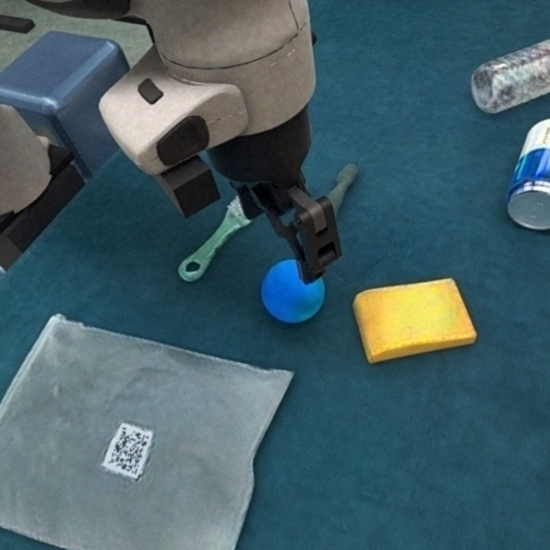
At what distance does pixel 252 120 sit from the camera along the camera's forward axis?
0.290 m

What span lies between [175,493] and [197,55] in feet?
1.151

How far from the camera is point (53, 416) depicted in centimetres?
49.7

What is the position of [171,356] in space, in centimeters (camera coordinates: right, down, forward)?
(-10.6, 8.3, 52.3)

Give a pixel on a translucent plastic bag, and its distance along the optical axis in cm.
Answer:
[124, 435], 47.1 cm

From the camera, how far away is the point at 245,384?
489 mm

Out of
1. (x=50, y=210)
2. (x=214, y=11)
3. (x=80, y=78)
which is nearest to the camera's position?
(x=214, y=11)

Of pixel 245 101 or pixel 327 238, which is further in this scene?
pixel 327 238

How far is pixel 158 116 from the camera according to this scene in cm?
27.6

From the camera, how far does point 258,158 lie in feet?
1.057

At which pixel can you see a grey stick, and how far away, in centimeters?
(337, 199), 60.3 centimeters

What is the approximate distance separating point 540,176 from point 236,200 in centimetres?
34.1

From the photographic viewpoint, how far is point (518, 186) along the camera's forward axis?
0.528m

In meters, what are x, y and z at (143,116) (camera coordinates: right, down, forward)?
(-0.073, -0.087, 0.281)

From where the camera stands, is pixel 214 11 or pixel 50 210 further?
pixel 50 210

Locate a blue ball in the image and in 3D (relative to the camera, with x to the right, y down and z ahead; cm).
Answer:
(279, 298), at (0.4, 2.3, 49.5)

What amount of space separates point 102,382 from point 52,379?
5.7 cm

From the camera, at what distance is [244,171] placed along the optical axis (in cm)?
33.2

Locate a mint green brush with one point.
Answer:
(237, 222)

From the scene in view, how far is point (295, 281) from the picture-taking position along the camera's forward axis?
49.3cm

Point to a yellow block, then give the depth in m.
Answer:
[429,320], 0.491 m
